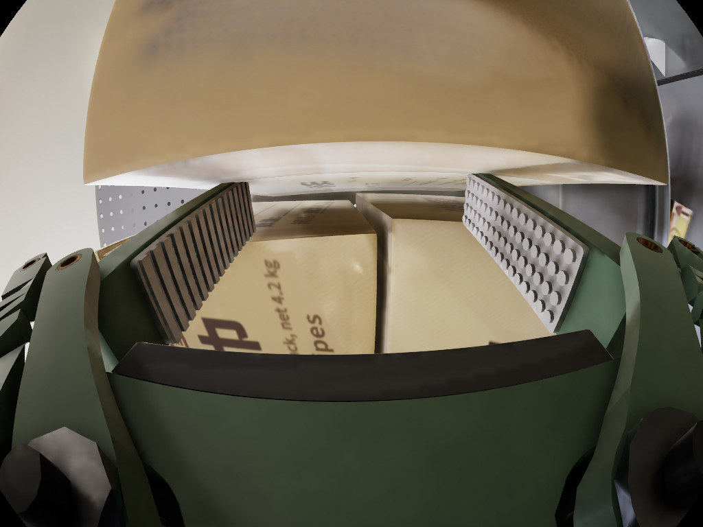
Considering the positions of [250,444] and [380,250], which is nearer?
[250,444]

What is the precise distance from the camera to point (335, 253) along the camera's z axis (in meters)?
0.153

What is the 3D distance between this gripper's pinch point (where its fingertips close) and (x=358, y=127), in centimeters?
7.3

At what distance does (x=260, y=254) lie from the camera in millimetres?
151

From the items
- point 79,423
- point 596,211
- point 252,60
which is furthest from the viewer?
point 596,211

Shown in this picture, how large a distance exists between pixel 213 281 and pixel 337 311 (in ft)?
0.326

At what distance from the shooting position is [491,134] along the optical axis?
0.046 m

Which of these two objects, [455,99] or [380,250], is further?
[380,250]

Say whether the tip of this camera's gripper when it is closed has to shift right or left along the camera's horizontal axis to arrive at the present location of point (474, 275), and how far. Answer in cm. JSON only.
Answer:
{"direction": "right", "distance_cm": 6.9}

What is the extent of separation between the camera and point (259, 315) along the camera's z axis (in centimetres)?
16.7

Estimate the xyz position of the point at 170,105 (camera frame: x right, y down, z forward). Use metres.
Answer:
(-0.035, -0.031, 0.042)

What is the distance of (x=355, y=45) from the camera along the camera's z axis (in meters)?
0.042

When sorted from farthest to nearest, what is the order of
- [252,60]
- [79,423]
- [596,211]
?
1. [596,211]
2. [252,60]
3. [79,423]

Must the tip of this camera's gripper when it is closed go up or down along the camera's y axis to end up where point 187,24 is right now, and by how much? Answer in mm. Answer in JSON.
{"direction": "up", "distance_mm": 20}

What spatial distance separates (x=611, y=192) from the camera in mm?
128

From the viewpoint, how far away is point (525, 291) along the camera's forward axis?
0.209 feet

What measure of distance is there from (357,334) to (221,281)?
0.291ft

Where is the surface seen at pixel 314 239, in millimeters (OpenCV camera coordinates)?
(-20, -13, 150)

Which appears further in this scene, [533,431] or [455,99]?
[455,99]

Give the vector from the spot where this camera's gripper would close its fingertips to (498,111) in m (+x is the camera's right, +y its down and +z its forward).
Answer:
(0.026, 0.001, -0.073)

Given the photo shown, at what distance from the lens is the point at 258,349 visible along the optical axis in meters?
0.178

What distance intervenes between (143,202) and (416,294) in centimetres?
42.2

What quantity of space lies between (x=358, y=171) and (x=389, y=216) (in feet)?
0.197

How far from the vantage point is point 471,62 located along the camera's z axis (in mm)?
43

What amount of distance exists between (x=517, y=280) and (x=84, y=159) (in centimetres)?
11.2

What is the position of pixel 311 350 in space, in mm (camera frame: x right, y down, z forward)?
(-26, 57, 180)

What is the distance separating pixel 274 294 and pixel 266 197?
0.790 feet
